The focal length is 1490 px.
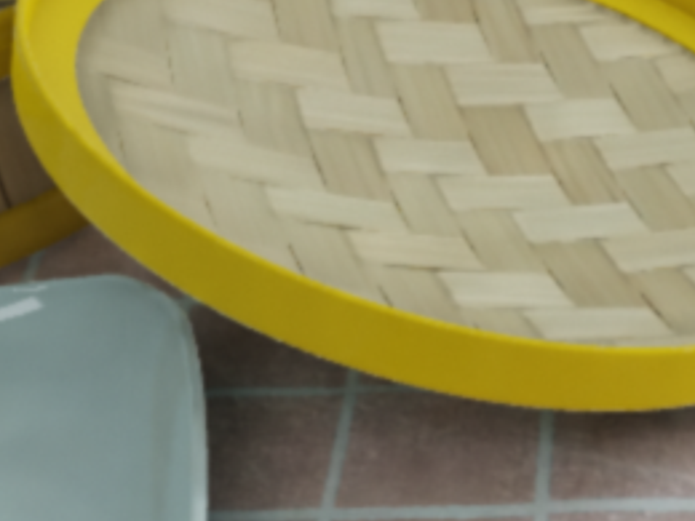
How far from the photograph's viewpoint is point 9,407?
1.194 feet

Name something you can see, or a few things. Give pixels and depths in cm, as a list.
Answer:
- bamboo steamer lid (576,220): 38.2 cm

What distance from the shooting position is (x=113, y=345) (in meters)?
0.361

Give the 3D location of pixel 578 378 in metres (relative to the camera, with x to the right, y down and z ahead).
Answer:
(0.046, 0.023, 0.296)

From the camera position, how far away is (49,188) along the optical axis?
43.0 centimetres

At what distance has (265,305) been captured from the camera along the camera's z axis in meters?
0.299

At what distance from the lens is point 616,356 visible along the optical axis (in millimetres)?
294

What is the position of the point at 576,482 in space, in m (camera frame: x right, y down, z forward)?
(0.051, 0.050, 0.331)

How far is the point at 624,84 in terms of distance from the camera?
17.21 inches

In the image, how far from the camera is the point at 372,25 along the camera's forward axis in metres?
0.439

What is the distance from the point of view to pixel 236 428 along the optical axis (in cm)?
36.3
